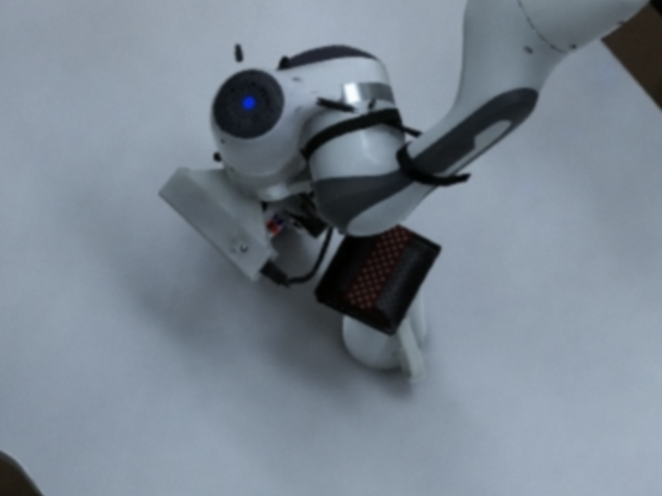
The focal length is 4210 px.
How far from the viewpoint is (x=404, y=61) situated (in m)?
4.436

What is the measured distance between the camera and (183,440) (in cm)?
425.7

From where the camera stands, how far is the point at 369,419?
426.5 centimetres

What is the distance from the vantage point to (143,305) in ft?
14.172

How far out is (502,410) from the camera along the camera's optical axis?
4268 mm

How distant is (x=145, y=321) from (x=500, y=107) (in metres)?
0.556

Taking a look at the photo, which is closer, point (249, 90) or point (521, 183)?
point (249, 90)

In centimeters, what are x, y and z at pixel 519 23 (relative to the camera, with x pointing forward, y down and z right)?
(389.7, -20.8, 17.5)

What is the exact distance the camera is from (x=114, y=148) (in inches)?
173.04

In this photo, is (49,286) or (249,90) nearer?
(249,90)

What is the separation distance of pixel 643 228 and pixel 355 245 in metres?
0.346

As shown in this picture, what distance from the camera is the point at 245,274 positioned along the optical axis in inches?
163.52

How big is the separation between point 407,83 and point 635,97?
0.785ft

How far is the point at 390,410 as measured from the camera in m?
4.269

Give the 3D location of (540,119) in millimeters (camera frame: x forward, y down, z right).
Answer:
(4406, -134, 219)

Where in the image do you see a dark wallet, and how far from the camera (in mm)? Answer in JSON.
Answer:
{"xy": [366, 291], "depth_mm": 4158}

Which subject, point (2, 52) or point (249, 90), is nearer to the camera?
point (249, 90)

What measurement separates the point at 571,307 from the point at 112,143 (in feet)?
1.675
